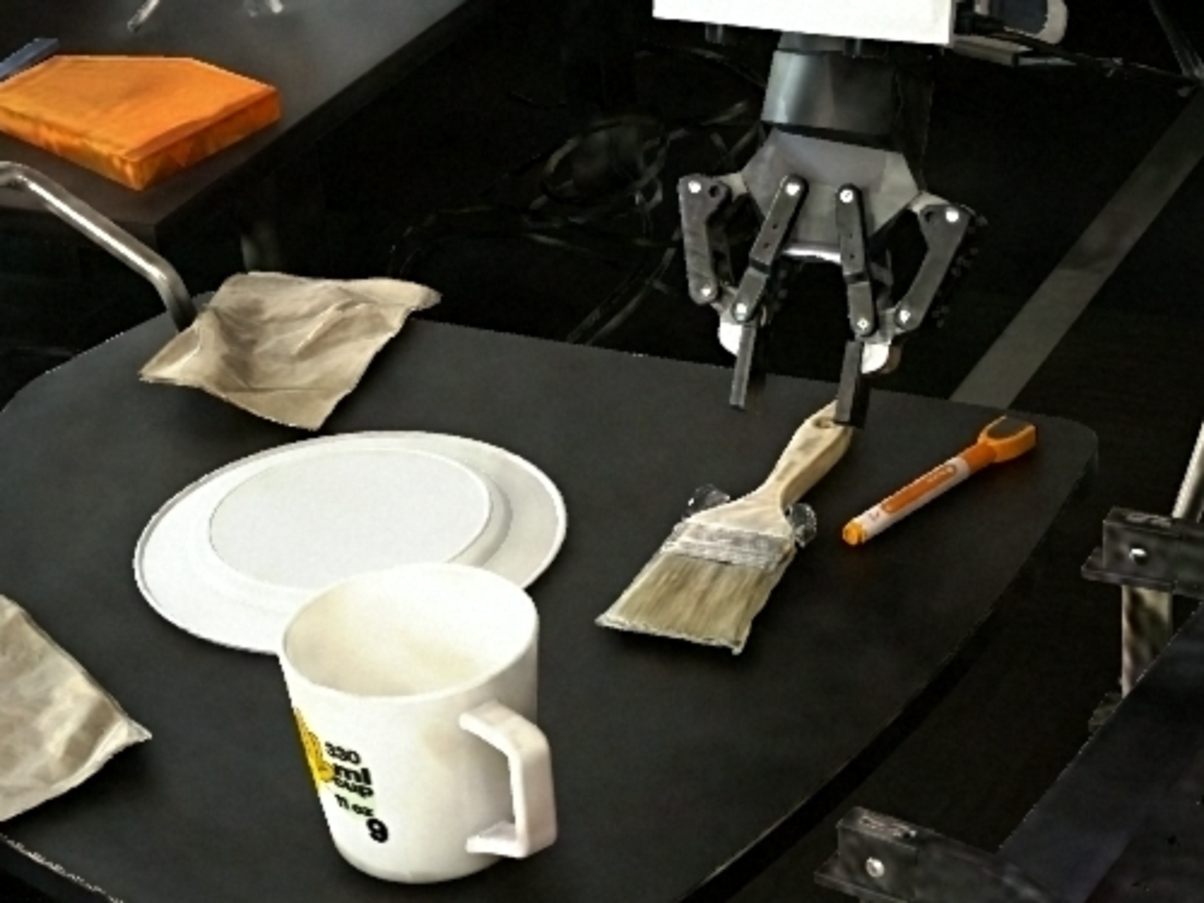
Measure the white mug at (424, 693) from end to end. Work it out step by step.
True size ~ 12.0 cm
Edge pixels: (389, 566), (474, 873)
Size in pixels = sqrt((474 - 389)**2 + (873 - 566)**2) = 319 px
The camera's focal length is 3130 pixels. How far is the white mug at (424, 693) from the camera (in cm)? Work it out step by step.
Distance = focal length * true size / size in pixels = 3130 * 12.0 / 319 = 117.7 cm
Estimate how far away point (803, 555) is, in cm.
133.4
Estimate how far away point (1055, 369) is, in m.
2.973
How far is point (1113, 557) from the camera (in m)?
1.113
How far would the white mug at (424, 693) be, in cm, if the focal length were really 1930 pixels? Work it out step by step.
Distance = focal length * true size / size in pixels = 1930 * 12.0 / 319 = 72.6 cm
